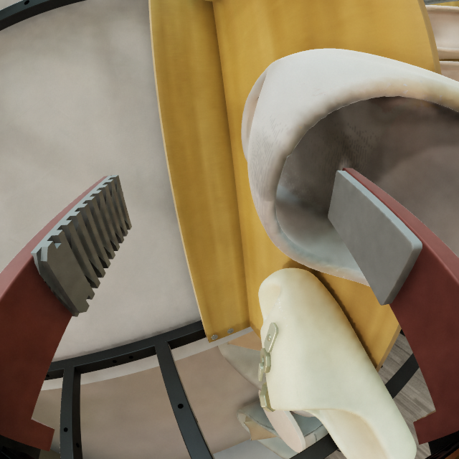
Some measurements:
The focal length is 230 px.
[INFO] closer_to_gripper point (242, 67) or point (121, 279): point (242, 67)
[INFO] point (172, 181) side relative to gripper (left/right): left
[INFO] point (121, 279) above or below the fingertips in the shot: below
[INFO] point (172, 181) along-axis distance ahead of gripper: 18.1 centimetres
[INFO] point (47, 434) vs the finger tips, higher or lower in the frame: lower
